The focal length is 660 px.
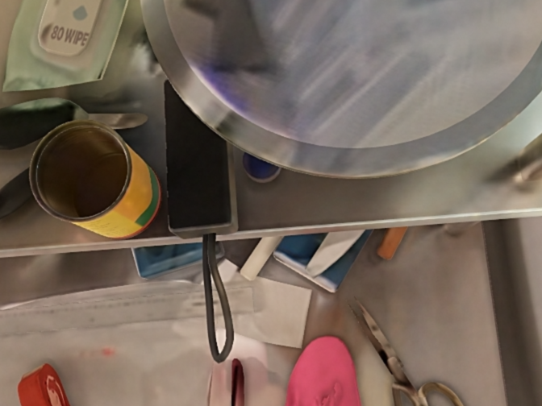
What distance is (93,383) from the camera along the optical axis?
829 millimetres

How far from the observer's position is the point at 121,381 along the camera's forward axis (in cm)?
82.7

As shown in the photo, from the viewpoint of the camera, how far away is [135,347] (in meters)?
0.834

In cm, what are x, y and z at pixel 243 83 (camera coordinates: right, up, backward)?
(-2.0, 8.3, -45.4)

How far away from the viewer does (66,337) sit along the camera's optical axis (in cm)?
84.1

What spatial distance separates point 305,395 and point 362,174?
0.432 metres

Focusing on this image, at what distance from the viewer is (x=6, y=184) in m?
0.561

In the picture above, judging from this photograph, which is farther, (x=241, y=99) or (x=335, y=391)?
(x=335, y=391)

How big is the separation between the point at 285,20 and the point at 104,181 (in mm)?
217

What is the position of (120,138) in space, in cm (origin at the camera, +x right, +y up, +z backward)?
(-10.8, 4.6, -46.4)

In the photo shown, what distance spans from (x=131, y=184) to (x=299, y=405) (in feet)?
1.406

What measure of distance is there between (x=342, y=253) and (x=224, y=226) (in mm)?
309

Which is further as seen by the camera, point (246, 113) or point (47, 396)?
point (47, 396)

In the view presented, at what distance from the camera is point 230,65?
0.457 meters

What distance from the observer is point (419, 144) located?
1.444ft

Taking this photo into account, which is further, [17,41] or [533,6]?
[17,41]

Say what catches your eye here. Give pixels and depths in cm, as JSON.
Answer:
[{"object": "yellow can", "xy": [77, 171], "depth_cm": 54.6}, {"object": "cake turntable", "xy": [391, 14], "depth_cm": 45.7}, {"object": "long flat strip", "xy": [94, 316], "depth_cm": 84.0}]

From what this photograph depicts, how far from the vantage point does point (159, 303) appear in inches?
33.00
